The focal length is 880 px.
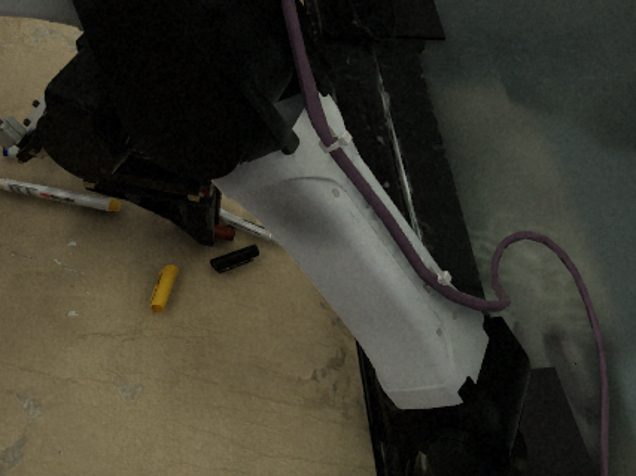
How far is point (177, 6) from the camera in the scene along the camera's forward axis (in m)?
0.368

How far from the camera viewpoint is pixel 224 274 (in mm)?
736

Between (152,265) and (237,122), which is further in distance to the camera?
(152,265)

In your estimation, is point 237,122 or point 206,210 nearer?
point 237,122

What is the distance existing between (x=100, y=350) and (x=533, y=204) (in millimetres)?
420

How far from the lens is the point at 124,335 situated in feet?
2.245

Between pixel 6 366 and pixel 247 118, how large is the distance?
14.24 inches

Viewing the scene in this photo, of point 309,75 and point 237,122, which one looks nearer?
point 237,122

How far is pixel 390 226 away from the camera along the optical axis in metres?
0.457

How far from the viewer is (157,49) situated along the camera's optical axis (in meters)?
0.369

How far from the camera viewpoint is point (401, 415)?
1.743 ft

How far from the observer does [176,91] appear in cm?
38.2

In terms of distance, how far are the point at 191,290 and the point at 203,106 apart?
35.6 centimetres

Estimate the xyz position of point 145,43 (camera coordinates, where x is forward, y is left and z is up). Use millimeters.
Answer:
(368, 73, 82)

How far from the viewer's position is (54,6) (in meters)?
0.398

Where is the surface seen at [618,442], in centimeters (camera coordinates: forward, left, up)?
(67.7, -23.2, -15.8)

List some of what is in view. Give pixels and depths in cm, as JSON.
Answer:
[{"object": "black pen cap", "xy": [215, 262], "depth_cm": 72.7}, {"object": "white pen", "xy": [24, 188], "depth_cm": 75.3}, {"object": "yellow pen cap", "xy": [167, 274], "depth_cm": 71.2}]

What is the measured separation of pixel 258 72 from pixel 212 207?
30.1cm
